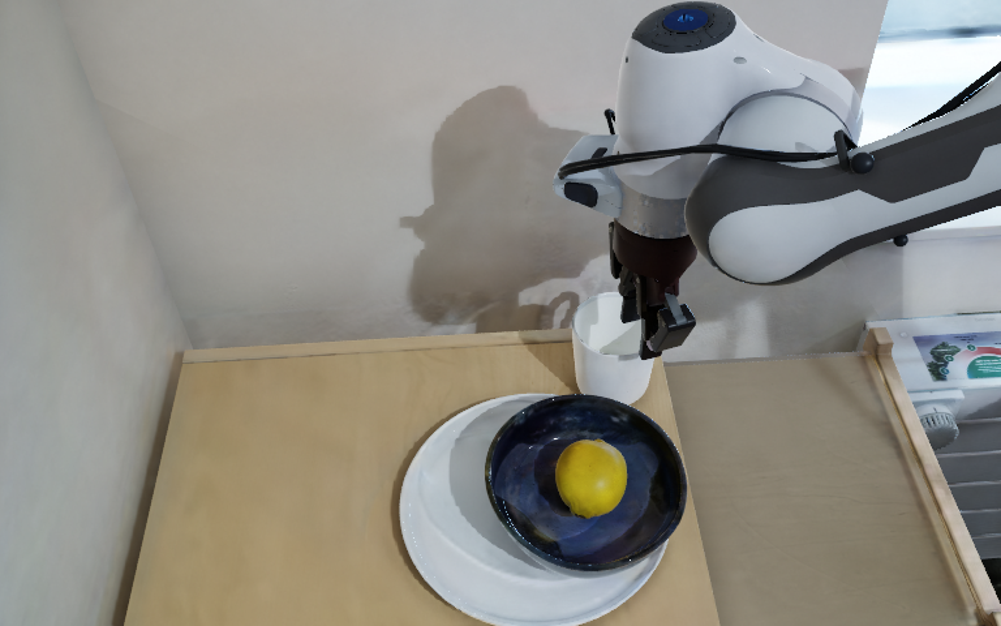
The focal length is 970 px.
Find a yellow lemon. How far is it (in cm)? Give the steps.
Pixel: (591, 485)
Edge pixels: (591, 440), (591, 517)
Size in pixels = 517 - 440 = 77 px
Physical size ≈ 7.1 cm
Distance = focal length × physical size / size in pixels = 970 × 7.1 / 77 = 89.4 cm
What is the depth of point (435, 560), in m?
0.918
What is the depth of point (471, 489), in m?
0.971
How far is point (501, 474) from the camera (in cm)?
94.3
